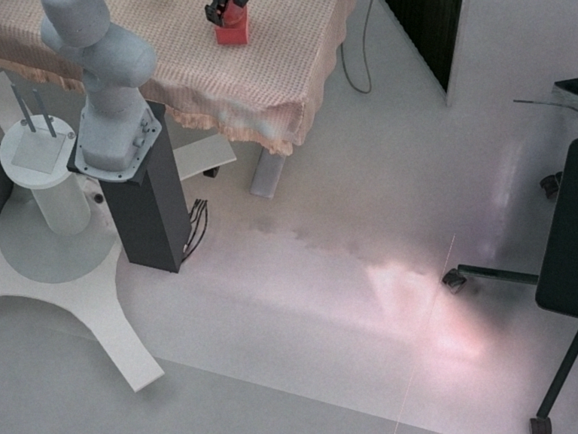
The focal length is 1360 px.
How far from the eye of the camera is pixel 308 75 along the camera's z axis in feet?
10.34

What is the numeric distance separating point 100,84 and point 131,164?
0.27 metres

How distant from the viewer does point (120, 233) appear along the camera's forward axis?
3.58 metres

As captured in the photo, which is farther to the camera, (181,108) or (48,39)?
(181,108)

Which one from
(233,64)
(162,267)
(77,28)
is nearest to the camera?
(77,28)

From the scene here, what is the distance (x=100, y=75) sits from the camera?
2.77m

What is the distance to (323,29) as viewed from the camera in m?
3.20

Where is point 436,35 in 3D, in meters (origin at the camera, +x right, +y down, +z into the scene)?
(0.406, -0.500, 3.750)

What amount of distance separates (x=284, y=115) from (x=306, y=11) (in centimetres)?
25.7

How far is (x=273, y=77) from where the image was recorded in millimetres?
3153

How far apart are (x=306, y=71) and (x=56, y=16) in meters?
0.77

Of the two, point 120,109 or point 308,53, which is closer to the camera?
point 120,109

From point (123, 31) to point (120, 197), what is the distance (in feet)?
2.21

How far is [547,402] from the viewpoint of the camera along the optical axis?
11.390 ft

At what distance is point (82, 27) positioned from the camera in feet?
8.48

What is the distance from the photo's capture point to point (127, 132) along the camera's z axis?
299.0 centimetres

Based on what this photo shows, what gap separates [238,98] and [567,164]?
0.82m

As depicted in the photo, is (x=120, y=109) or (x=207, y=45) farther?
(x=207, y=45)

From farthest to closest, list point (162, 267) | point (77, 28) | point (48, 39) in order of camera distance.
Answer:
point (162, 267) > point (48, 39) > point (77, 28)

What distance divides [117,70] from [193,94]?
1.631 feet

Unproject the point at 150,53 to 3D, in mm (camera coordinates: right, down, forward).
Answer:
(-279, -329, 2751)

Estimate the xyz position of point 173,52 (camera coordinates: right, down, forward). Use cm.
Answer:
(-27.0, -38.4, 318.8)

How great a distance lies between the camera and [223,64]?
3.17 m
